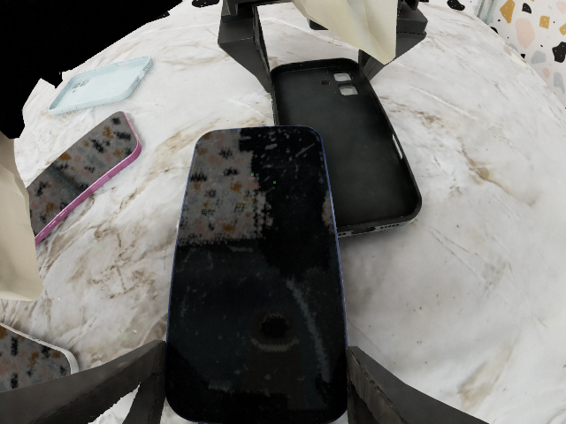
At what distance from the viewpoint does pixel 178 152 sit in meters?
0.18

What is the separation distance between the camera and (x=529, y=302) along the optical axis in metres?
0.11

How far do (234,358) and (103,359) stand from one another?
10.2 centimetres

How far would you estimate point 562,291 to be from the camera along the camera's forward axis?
107 mm

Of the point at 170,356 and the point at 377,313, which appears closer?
the point at 170,356

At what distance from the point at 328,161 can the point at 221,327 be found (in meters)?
0.11

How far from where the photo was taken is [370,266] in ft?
0.43

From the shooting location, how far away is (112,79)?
0.773 feet

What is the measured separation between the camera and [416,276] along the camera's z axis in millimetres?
127

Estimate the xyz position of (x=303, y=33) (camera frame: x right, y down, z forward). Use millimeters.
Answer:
(23, -200, 244)

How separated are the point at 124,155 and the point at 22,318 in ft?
0.54

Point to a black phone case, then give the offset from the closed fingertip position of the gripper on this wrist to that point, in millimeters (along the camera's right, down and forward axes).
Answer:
(363, 132), offset (63, -110, 74)

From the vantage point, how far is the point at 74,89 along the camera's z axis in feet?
0.80

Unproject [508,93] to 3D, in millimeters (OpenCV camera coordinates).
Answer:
(256, -135, 196)

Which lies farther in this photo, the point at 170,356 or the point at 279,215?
the point at 279,215

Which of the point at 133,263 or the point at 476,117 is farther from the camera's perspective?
the point at 476,117

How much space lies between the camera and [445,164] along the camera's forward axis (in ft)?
0.52

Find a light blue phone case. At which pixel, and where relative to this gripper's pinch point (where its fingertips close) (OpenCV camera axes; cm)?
[113,84], offset (-18.4, -20.4, 14.3)

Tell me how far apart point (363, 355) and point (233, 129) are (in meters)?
0.13
